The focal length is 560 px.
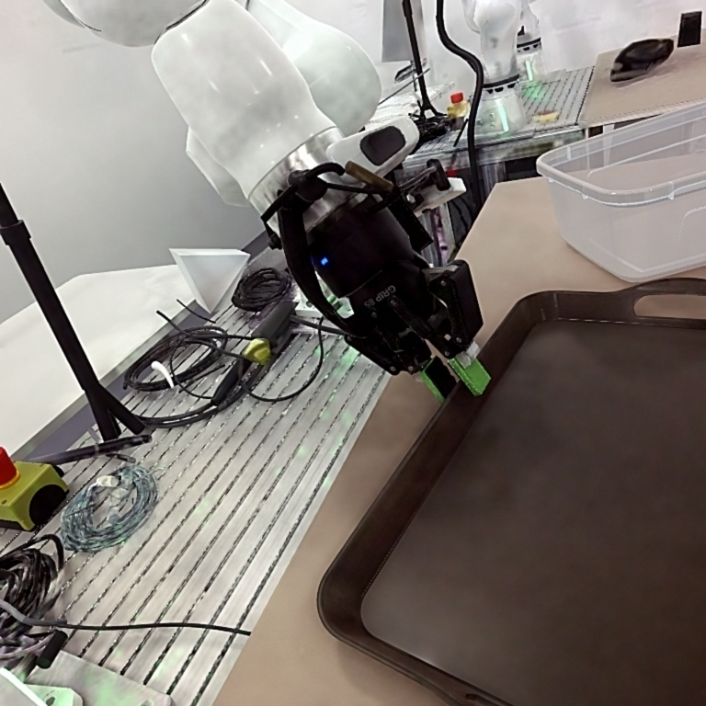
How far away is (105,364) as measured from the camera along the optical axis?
1010mm

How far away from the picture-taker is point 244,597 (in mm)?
547

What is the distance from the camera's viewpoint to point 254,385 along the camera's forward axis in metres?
0.890

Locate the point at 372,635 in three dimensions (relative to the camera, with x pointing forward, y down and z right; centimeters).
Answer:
(32.3, 16.4, 1.2)

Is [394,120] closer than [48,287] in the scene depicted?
Yes

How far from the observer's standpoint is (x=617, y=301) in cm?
51.7

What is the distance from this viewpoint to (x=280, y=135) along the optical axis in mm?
386

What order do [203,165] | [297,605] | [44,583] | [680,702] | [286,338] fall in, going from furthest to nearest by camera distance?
1. [286,338]
2. [44,583]
3. [203,165]
4. [297,605]
5. [680,702]

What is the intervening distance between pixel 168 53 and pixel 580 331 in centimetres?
41.2

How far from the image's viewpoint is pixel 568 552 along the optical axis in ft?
1.096

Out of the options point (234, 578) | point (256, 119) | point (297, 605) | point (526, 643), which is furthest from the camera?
point (234, 578)

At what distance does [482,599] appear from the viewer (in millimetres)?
323

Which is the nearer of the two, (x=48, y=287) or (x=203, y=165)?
(x=203, y=165)

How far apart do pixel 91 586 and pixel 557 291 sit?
590mm

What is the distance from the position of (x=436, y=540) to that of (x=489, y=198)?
684mm

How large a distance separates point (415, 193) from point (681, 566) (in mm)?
332

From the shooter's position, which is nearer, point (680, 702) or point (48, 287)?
point (680, 702)

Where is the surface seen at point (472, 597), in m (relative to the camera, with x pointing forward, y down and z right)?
(0.326, 0.144, 0.070)

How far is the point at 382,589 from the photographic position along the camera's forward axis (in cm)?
34.7

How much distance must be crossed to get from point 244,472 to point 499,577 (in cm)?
44.3

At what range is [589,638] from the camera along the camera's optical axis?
11.39 inches

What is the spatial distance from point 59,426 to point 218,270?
14.97 inches

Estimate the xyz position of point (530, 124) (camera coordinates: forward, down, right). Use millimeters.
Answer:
(1744, -718, 559)
